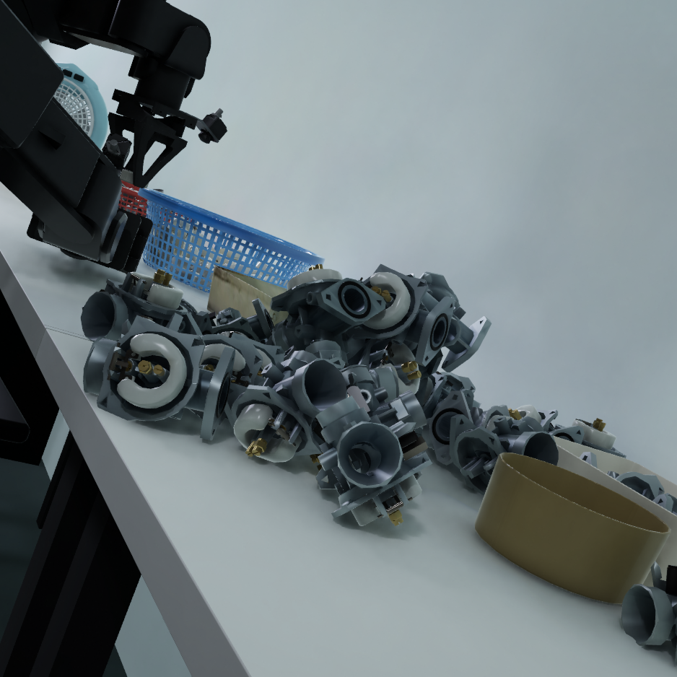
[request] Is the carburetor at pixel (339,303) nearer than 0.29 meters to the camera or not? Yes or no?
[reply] no
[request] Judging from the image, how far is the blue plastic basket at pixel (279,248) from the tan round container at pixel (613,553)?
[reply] 0.771 meters
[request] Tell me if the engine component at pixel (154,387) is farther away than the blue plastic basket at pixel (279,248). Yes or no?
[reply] no
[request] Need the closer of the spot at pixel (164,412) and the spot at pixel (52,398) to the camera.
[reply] the spot at pixel (164,412)
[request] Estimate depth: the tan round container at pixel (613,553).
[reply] 0.540 meters
